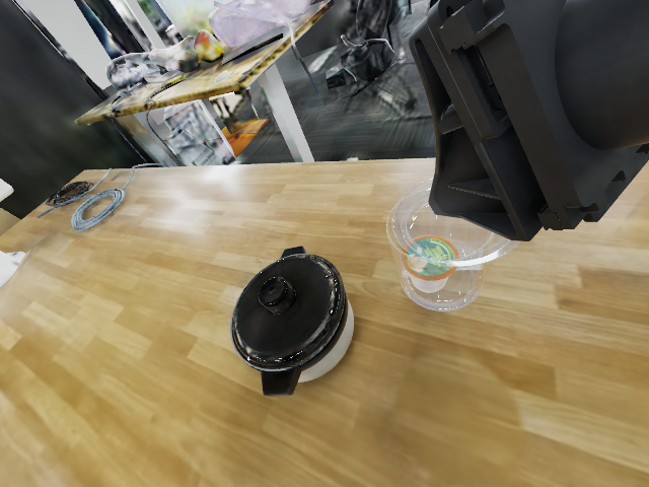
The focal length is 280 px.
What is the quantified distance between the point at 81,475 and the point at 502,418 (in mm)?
429

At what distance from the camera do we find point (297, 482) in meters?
0.237

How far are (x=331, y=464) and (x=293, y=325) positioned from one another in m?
0.121

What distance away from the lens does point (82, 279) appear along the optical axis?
1.823 feet

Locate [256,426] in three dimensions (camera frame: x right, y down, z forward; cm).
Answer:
(-6.8, 18.2, 27.5)

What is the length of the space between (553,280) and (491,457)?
17.1 cm

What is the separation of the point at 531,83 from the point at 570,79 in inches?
0.47

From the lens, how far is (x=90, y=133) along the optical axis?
1.516 m

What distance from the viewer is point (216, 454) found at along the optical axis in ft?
0.890

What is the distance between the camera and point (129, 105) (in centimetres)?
112.4

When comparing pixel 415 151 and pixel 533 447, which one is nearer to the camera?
pixel 533 447

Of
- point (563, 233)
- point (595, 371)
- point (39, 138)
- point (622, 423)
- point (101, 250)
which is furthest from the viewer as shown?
point (39, 138)

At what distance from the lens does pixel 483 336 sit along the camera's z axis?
0.261m

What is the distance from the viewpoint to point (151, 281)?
0.478 meters

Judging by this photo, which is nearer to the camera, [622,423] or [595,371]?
[622,423]

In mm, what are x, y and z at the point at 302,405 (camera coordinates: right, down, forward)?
(-22, 160, 274)

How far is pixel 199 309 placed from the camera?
0.400 meters
